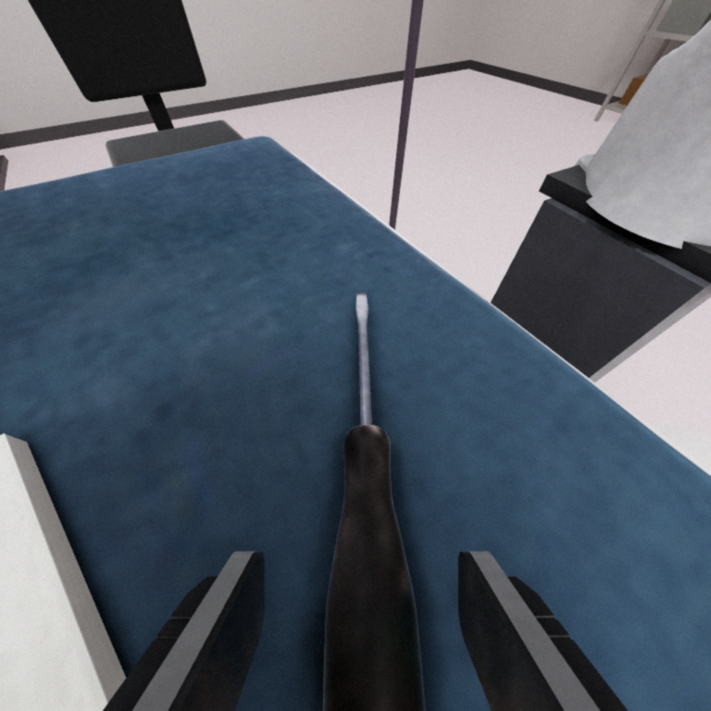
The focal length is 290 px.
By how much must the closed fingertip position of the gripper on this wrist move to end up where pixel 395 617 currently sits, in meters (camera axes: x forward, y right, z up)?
(0.009, 0.010, -0.013)

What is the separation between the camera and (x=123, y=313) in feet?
0.606

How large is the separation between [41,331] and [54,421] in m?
0.072

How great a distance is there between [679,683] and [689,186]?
0.899 feet

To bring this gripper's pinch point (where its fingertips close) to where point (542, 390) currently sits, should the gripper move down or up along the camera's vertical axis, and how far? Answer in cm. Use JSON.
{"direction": "up", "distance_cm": 4.2}

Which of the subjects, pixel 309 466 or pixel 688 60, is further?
pixel 688 60

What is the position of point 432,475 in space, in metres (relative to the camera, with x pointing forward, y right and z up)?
(0.128, 0.034, -0.053)

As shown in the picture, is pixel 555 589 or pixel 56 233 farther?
pixel 56 233

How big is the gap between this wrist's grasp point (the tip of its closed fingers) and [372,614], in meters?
0.014

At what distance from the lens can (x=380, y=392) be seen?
15.2cm

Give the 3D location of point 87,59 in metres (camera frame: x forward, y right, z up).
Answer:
(0.887, -0.827, 0.913)

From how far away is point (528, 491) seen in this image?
124mm

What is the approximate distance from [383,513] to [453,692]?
0.056m

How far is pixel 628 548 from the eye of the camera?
112 millimetres

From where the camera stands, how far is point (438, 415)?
0.145 meters

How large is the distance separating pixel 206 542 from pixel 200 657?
78 mm

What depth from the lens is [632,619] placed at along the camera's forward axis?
0.100 m

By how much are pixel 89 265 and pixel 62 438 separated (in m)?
0.142

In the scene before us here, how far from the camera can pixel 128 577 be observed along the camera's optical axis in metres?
0.107

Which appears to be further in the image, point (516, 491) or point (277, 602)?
point (516, 491)

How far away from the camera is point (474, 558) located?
0.229 ft

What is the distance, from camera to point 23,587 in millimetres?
96

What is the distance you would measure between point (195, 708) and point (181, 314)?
184mm

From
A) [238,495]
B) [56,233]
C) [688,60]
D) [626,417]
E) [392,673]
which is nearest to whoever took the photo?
[392,673]

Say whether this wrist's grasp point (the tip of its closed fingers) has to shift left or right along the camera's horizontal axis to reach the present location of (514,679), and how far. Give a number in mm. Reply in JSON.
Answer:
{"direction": "right", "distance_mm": 26}

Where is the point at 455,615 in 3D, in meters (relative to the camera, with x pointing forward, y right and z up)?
(0.101, 0.035, -0.091)

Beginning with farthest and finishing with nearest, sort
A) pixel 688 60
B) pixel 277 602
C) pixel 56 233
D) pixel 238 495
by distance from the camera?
pixel 56 233 → pixel 688 60 → pixel 238 495 → pixel 277 602
